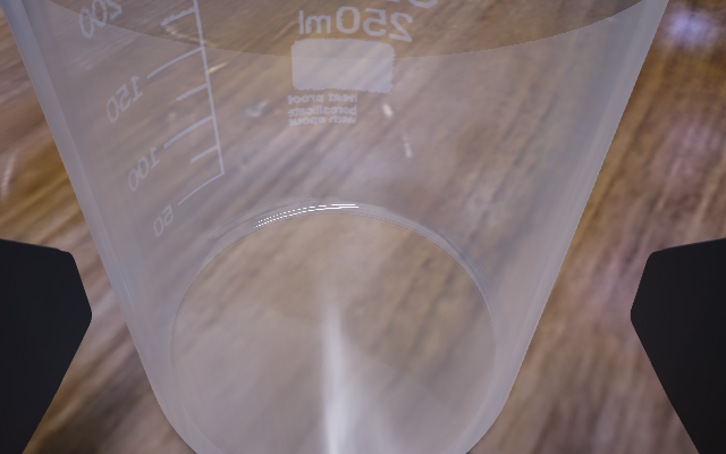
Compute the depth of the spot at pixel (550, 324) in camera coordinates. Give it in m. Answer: 0.129 m
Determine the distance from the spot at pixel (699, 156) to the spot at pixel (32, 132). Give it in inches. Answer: 6.8 in
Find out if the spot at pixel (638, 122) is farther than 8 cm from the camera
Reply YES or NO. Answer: YES
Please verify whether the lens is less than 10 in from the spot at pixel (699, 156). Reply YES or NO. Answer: YES
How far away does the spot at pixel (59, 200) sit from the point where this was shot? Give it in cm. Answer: 14.8 cm
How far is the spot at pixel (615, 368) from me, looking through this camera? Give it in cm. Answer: 12.3 cm
